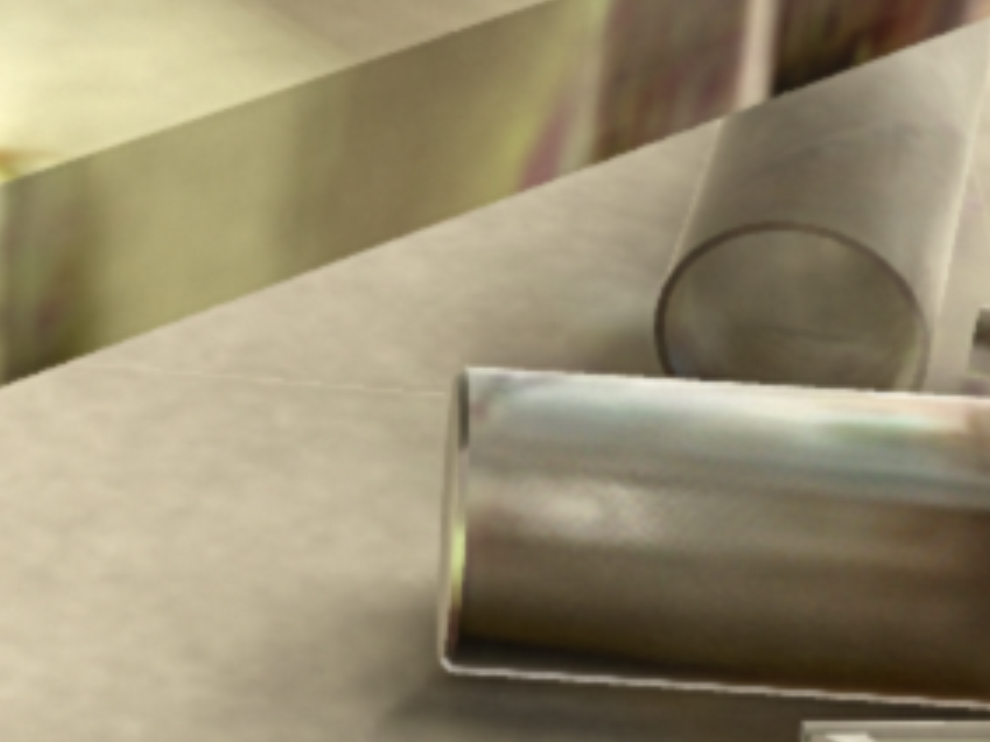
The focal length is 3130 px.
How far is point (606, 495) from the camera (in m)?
1.287
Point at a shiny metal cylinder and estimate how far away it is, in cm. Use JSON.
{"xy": [851, 502], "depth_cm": 128.0}
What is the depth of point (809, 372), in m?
1.566
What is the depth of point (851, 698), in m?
1.325
